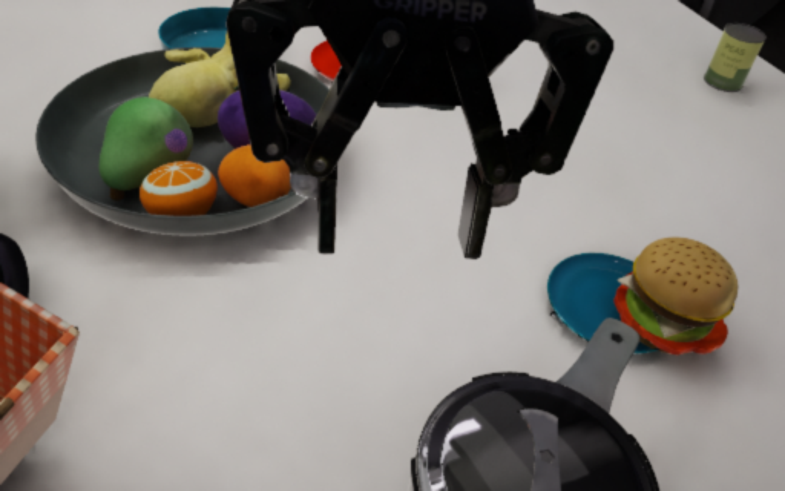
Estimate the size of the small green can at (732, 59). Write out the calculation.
Actual span ~ 7.6 cm
Edges: (718, 90), (749, 24)
Span in pixels = sqrt((749 - 718)**2 + (90 - 24)**2) = 73 px
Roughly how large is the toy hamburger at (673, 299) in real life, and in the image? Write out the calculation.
Actual span ~ 8.0 cm
Edges: (661, 352), (689, 239)
Span in pixels = sqrt((689 - 661)**2 + (352 - 239)**2) = 116 px
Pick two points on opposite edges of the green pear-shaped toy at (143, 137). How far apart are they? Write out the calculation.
Actual span ~ 7.4 cm
Edges: (99, 164), (182, 115)
Span in pixels = sqrt((182 - 99)**2 + (164 - 115)**2) = 96 px
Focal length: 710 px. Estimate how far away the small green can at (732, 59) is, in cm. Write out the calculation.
Distance from the camera = focal length * actual span / span in pixels = 710 * 7.6 / 73 = 73.9 cm
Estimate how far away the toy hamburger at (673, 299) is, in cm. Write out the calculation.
Distance from the camera = focal length * actual span / span in pixels = 710 * 8.0 / 116 = 49.0 cm
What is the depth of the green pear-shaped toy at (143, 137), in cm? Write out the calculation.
Distance from the camera = focal length * actual span / span in pixels = 710 * 7.4 / 96 = 54.7 cm
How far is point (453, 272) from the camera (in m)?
0.549
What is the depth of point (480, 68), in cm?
25.8
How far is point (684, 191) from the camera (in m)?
0.653
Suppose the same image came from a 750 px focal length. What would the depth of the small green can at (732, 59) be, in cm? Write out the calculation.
Distance from the camera = focal length * actual span / span in pixels = 750 * 7.6 / 73 = 78.1 cm
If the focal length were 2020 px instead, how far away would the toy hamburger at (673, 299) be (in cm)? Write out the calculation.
Distance from the camera = focal length * actual span / span in pixels = 2020 * 8.0 / 116 = 139.3 cm
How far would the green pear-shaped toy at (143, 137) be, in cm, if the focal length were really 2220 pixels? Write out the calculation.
Distance from the camera = focal length * actual span / span in pixels = 2220 * 7.4 / 96 = 171.1 cm
